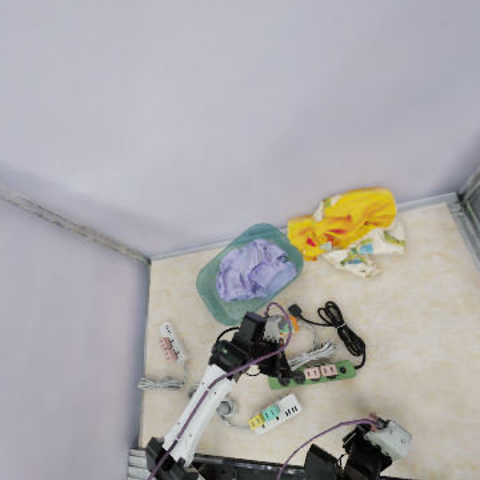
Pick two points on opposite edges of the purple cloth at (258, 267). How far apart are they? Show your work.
Real size ~ 28.3 cm
Edges: (221, 299), (281, 248)
Size in the image = sqrt((281 - 221)**2 + (299 - 248)**2) = 79 px
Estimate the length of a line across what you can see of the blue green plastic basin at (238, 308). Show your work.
Real size ~ 37.4 cm
Edges: (207, 307), (289, 239)
Size in the image = sqrt((289 - 207)**2 + (307 - 239)**2) = 107 px
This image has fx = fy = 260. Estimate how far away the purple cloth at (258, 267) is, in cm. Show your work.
Distance = focal length * real size / size in the image = 260 * 28.3 / 79 = 93.1 cm
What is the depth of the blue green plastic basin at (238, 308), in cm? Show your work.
Distance = focal length * real size / size in the image = 260 * 37.4 / 107 = 90.9 cm
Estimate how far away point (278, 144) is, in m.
0.612
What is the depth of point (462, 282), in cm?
71.5
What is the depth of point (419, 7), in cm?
37.2
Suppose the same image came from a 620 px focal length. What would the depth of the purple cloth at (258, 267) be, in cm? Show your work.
Distance = focal length * real size / size in the image = 620 * 28.3 / 79 = 222.1 cm
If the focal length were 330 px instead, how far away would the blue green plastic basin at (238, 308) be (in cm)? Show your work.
Distance = focal length * real size / size in the image = 330 * 37.4 / 107 = 115.3 cm
